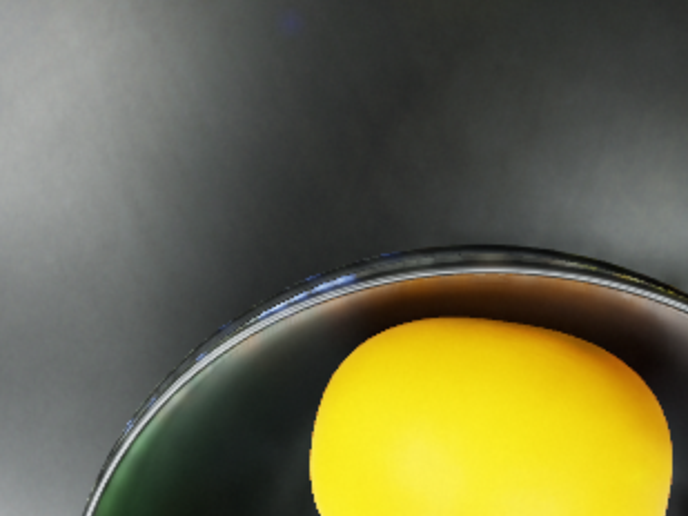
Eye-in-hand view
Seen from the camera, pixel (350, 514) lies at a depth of 19.8 centimetres.
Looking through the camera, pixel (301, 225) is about 27.4 centimetres away.
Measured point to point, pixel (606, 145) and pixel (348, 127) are 6.6 centimetres apart.
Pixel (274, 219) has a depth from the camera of 27.4 centimetres.
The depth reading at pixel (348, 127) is 27.0 centimetres.
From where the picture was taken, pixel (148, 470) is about 22.7 centimetres away.
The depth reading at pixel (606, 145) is 27.0 centimetres.
